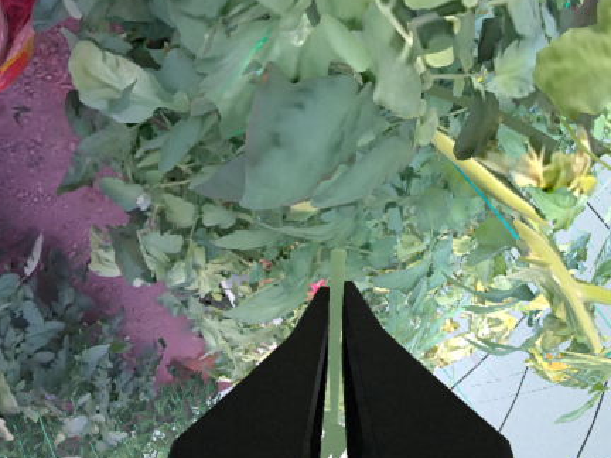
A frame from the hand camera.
Prompt: Is the small green side shoot at pixel <335, 445> or the surface at <415, 58> the nearer one? Answer in a sentence.
Response: It looks like the small green side shoot at pixel <335, 445> is nearer.

Prompt: Is the surface at <269, 211> nearer the camera than the surface at <480, 126> is?
Response: No

Prompt: Depth reading at the surface at <300, 36>? Measure in mm. Tell me briefly.
Response: Roughly 214 millimeters.

Prompt: Are the camera and the surface at <282, 235> more than 200 millimeters apart?
Response: Yes

Prompt: Depth of the surface at <55, 325> from the viewer? Measure in mm. Tell me briefly.
Response: 956 millimeters, roughly.

Prompt: Estimate the real-world distance between the surface at <480, 126> and the small green side shoot at pixel <335, 445>. Measure in mm. Tell me briefly.
Response: About 227 millimeters apart.

